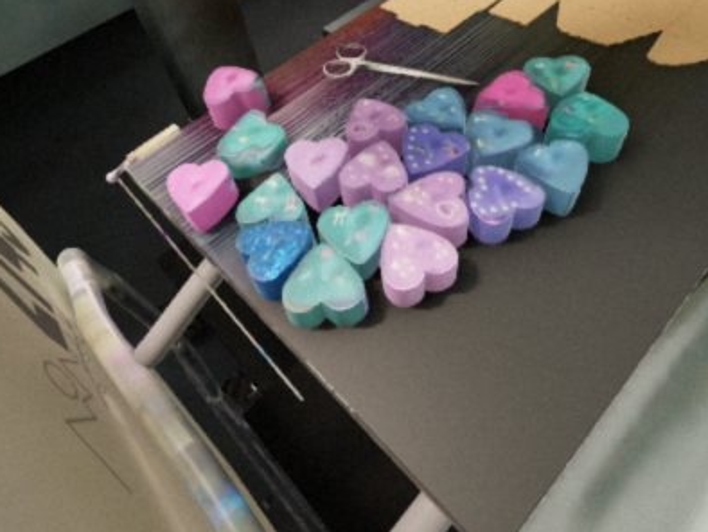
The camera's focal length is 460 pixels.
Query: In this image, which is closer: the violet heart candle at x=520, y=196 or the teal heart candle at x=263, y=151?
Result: The violet heart candle is in front.
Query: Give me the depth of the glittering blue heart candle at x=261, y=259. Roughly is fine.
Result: The glittering blue heart candle at x=261, y=259 sits about 0.24 m away.
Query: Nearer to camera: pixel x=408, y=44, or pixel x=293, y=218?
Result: That's pixel x=293, y=218.
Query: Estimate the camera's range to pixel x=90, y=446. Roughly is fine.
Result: The depth is 0.24 m.
